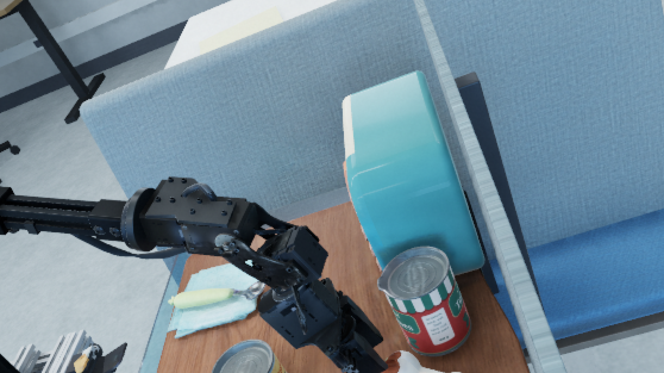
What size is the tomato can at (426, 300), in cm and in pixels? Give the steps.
Actual size ~ 10.4 cm
Edge pixels: (402, 252), (452, 351)
Apparent size = sqrt((452 - 402)**2 + (351 - 252)**2) = 111 px
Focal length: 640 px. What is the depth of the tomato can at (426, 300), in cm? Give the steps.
Distance = focal length * actual size / apparent size = 640 * 10.4 / 111 = 60.0 cm
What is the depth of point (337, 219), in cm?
84.6
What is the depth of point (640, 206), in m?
0.92
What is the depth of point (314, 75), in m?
0.87
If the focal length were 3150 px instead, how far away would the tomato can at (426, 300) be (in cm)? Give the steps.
Distance = focal length * actual size / apparent size = 3150 * 10.4 / 111 = 295.1 cm
